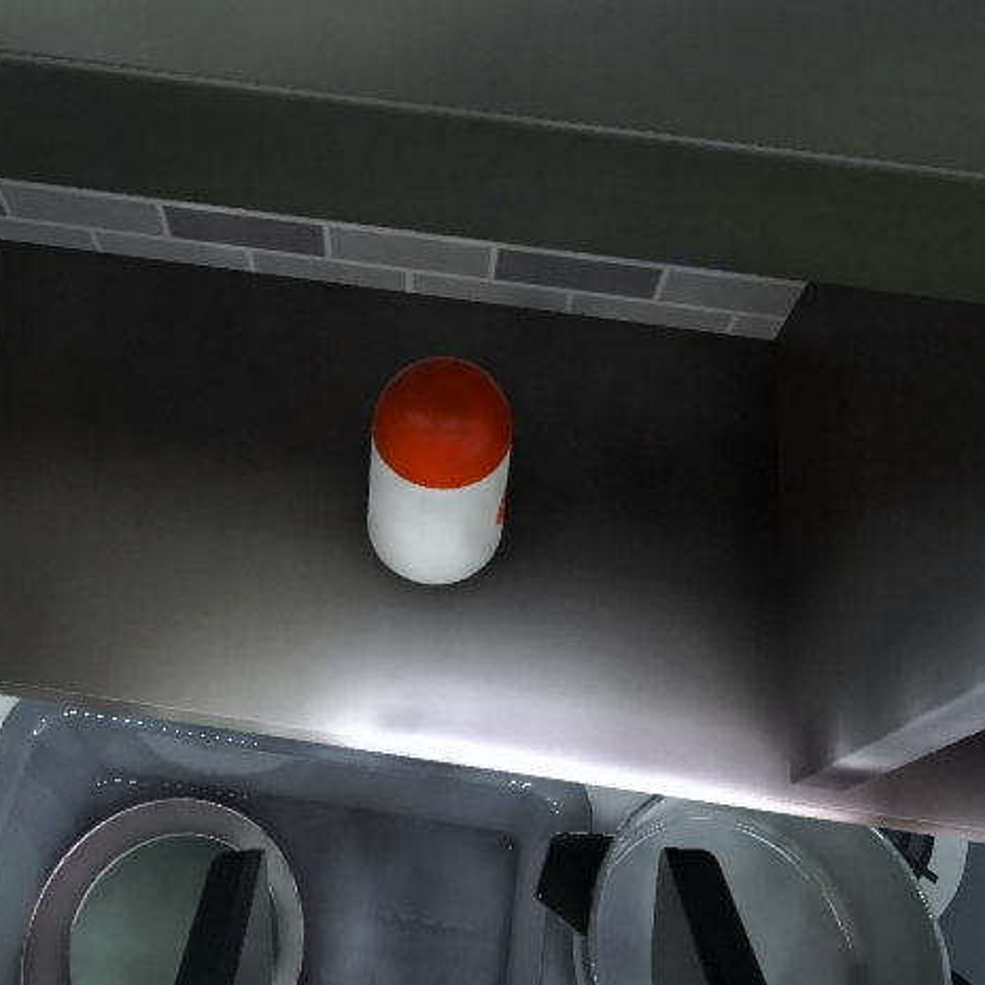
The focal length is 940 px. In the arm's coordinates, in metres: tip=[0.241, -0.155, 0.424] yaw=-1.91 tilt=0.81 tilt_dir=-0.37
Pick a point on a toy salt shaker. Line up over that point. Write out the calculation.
Toy salt shaker: pixel (438, 461)
Where the gripper would land: (416, 967)
Gap right in the picture ≈ -0.002 m
Gap up in the picture ≈ 0.081 m
Picture right, in the arm's axes = (cos(yaw), sin(yaw)) = (cos(-1.91), sin(-1.91)) = (-0.333, -0.943)
Picture up, in the arm's axes = (-sin(yaw), cos(yaw)) = (0.943, -0.333)
Move = gap right * picture right + gap up * picture up = -0.002 * (-0.333, -0.943) + 0.081 * (0.943, -0.333) = (0.077, -0.025) m
Goal = tip + move = (0.241, -0.155) + (0.077, -0.025) = (0.318, -0.180) m
Distance to move = sqrt(0.077^2 + (-0.025)^2) = 0.081 m
Lined up before the move (within 0.02 m)? 0.081 >= 0.02, so no
